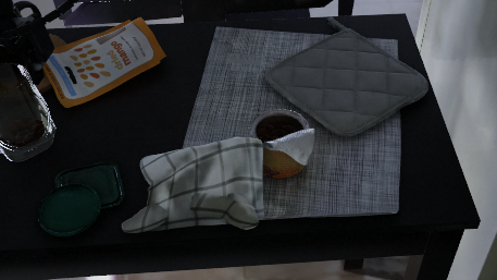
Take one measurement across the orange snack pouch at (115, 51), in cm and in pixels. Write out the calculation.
Actual size ≈ 18.7 cm
Endpoints: (51, 84), (153, 33)
Size in the image = √((153 - 51)² + (84 - 33)²) = 114 px
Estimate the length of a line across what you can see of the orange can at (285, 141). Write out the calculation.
Actual size ≈ 10.2 cm
Endpoints: (275, 109), (296, 175)
Size in the image = √((296 - 275)² + (175 - 109)²) = 69 px
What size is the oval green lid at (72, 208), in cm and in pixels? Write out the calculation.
Actual size ≈ 8.5 cm
Endpoints: (39, 220), (99, 199)
Size in the image = √((99 - 39)² + (220 - 199)²) = 64 px
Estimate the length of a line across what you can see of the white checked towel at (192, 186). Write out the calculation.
Actual size ≈ 10.7 cm
Endpoints: (191, 147), (193, 225)
Size in the image = √((193 - 191)² + (225 - 147)²) = 78 px
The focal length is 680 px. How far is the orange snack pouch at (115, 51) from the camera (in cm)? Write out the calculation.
Distance = focal length · actual size / size in the image = 680 · 18.7 / 114 = 111.5 cm
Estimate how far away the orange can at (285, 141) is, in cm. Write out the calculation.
Distance = focal length · actual size / size in the image = 680 · 10.2 / 69 = 100.5 cm
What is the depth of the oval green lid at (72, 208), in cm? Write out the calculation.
Distance = focal length · actual size / size in the image = 680 · 8.5 / 64 = 90.3 cm
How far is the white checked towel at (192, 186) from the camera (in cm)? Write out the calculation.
Distance = focal length · actual size / size in the image = 680 · 10.7 / 78 = 93.3 cm
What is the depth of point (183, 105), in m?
1.101
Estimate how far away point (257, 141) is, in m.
0.924
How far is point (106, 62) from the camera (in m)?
1.123
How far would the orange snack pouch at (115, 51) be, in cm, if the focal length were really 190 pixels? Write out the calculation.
Distance = focal length · actual size / size in the image = 190 · 18.7 / 114 = 31.2 cm
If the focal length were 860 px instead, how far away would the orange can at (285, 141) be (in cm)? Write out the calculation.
Distance = focal length · actual size / size in the image = 860 · 10.2 / 69 = 127.1 cm
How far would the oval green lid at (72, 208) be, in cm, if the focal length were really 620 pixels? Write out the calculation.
Distance = focal length · actual size / size in the image = 620 · 8.5 / 64 = 82.3 cm
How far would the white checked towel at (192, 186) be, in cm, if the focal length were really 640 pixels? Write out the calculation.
Distance = focal length · actual size / size in the image = 640 · 10.7 / 78 = 87.8 cm
